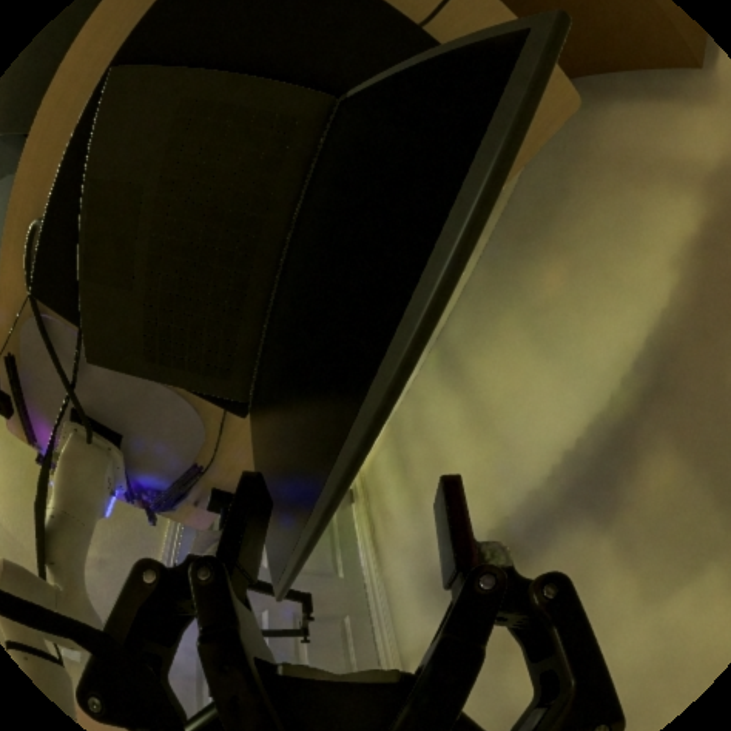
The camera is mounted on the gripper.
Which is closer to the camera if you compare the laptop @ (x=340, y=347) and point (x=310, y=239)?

the laptop @ (x=340, y=347)

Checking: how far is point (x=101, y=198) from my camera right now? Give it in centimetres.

about 20.6 cm

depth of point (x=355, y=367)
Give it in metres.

about 0.107 m

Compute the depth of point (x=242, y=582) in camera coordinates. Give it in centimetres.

about 8.3 cm

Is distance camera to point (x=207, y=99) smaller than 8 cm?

no

